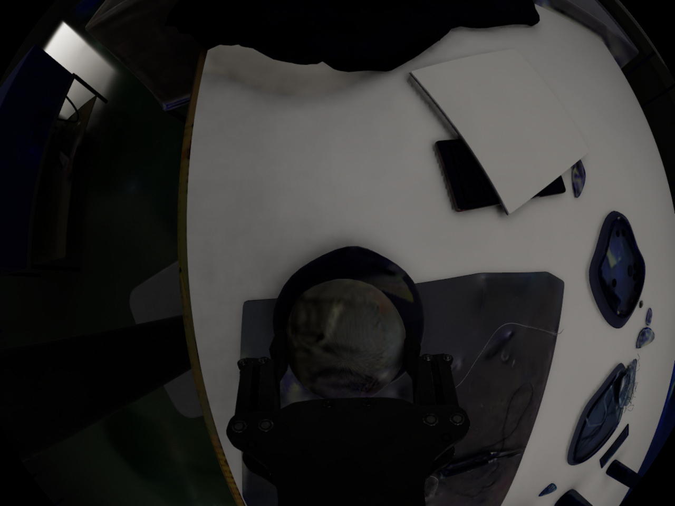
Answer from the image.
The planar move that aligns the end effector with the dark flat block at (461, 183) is 11 cm to the right and 9 cm up.
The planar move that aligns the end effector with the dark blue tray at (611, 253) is 37 cm to the right and 3 cm up.
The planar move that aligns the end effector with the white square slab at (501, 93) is 19 cm to the right and 20 cm up.
